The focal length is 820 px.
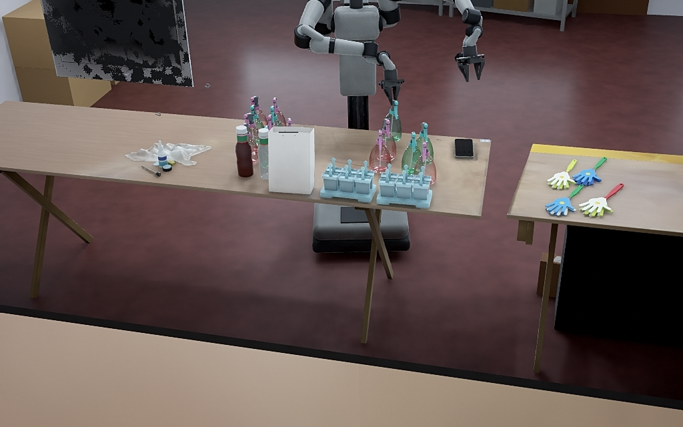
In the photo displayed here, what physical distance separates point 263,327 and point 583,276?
4.632 feet

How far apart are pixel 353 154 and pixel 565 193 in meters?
0.897

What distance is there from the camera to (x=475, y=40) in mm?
3334

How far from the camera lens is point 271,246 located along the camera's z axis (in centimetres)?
423.5

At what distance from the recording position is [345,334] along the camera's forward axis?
11.865 ft

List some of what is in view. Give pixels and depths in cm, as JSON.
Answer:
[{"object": "dark red sauce bottle", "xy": [245, 161], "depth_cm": 327.5}, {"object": "white hand clapper", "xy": [602, 205], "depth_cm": 298.3}, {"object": "white paper gift bag", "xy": [300, 168], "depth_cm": 315.4}, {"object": "thin plastic bag", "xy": [179, 153], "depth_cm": 346.3}, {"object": "light blue popsicle mold", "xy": [361, 197], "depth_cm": 311.5}]

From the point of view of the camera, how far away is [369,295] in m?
3.556

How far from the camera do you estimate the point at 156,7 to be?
287.9 centimetres

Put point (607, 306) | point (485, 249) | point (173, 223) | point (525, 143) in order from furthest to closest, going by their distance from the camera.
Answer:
point (525, 143), point (173, 223), point (485, 249), point (607, 306)

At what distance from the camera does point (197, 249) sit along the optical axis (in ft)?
13.873

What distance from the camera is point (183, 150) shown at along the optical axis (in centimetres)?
348.5

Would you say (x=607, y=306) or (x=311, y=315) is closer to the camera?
(x=607, y=306)

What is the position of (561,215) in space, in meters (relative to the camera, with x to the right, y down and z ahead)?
(0.802, 0.006, 2.970)

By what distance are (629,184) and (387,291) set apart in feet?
4.104

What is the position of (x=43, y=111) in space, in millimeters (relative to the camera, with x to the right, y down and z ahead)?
(-1440, -495, 3947)

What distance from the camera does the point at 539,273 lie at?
12.337 feet

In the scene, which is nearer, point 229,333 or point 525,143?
point 229,333

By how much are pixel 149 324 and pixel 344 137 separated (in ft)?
4.031
